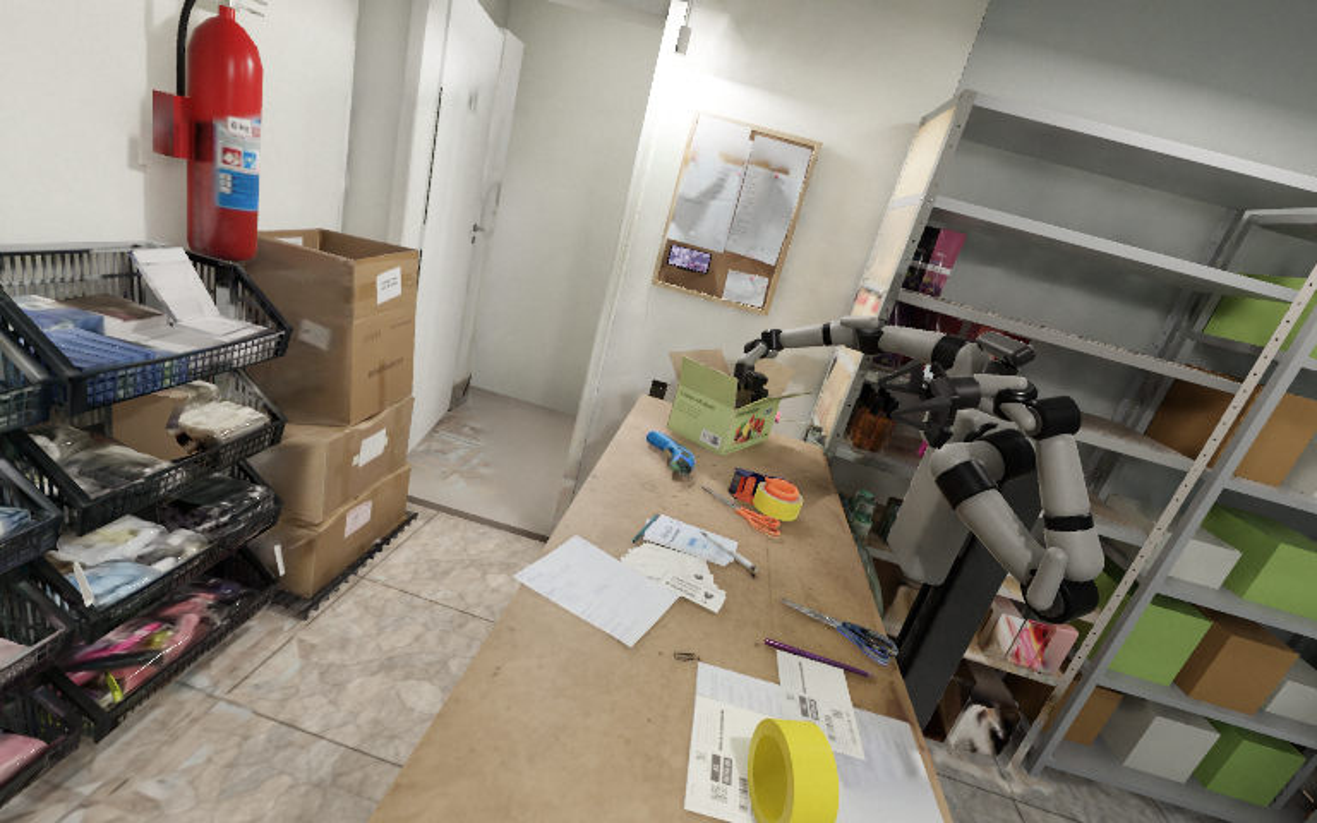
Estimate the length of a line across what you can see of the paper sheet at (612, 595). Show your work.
True size ~ 20.7 cm
Edge pixels: (545, 556), (656, 621)
Size in pixels = sqrt((656 - 545)**2 + (621 - 556)**2) = 129 px
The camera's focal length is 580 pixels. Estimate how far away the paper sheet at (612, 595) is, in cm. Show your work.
Distance = focal length * true size / size in pixels = 580 * 20.7 / 129 = 93.1 cm
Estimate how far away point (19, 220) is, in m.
1.265
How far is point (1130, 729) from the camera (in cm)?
211.2
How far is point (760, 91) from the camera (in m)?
1.926
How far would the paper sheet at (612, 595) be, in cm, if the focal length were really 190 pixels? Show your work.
Distance = focal length * true size / size in pixels = 190 * 20.7 / 129 = 30.5 cm
